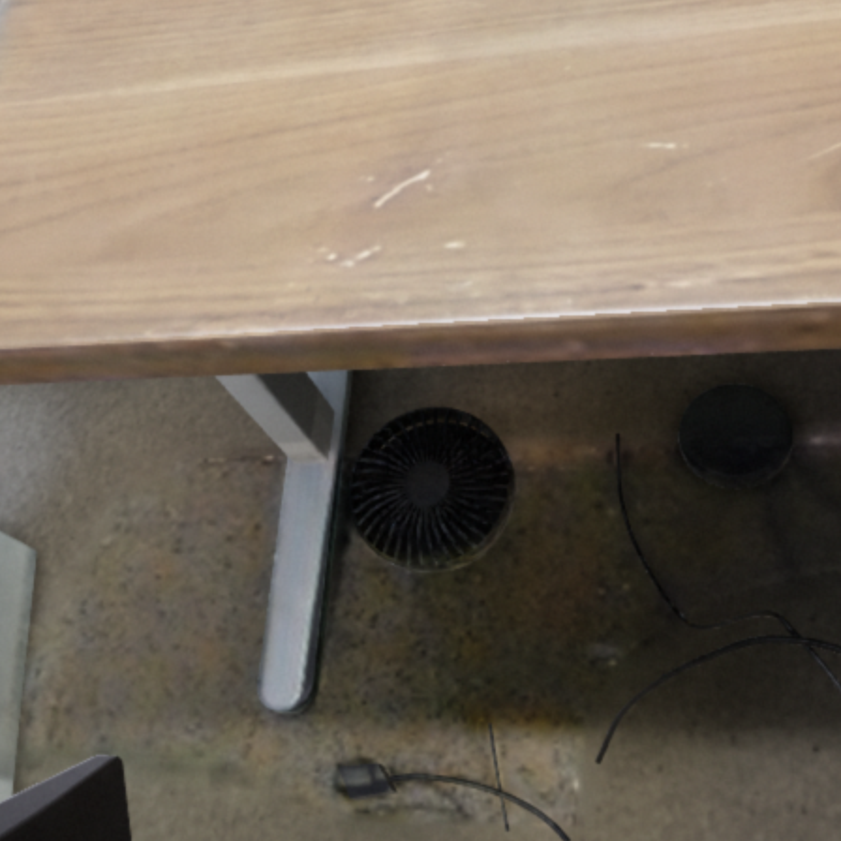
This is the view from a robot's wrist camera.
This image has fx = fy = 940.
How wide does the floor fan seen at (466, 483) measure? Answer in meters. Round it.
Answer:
About 0.21 meters.
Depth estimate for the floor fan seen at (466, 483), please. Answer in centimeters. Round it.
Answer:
About 117 centimeters.
